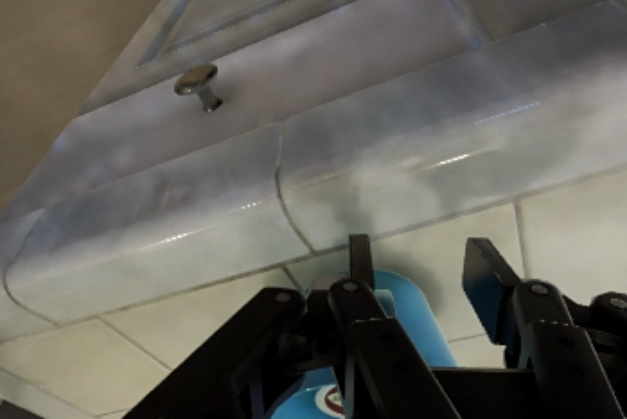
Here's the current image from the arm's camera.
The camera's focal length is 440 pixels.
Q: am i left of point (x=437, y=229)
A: yes
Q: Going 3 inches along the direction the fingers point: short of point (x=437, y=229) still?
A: no
